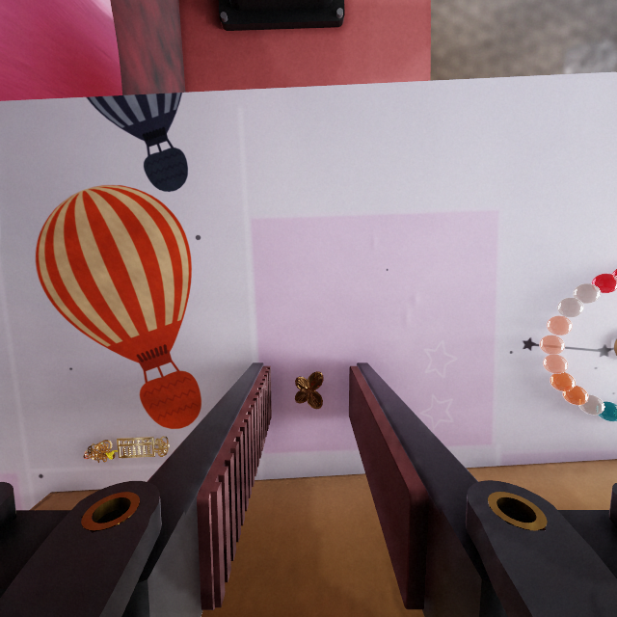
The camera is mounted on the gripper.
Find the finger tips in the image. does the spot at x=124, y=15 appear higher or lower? higher
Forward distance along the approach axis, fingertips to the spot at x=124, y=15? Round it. 23cm
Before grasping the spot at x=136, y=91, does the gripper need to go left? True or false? true
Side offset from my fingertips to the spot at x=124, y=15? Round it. left 20cm
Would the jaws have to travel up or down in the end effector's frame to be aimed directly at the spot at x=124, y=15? up
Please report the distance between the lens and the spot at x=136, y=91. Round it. 33cm
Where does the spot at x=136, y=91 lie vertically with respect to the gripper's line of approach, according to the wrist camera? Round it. up 25cm
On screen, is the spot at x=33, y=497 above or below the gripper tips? below
